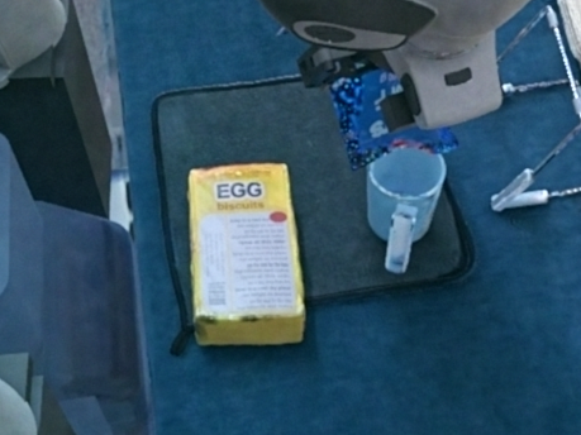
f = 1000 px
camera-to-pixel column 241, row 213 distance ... 991 millimeters
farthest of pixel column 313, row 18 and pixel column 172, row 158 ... Pixel column 172, row 158
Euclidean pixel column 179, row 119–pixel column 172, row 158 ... 53 millimeters
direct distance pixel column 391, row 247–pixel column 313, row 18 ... 416 millimeters
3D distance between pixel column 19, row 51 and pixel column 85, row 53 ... 196 millimeters
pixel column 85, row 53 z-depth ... 1321 millimeters
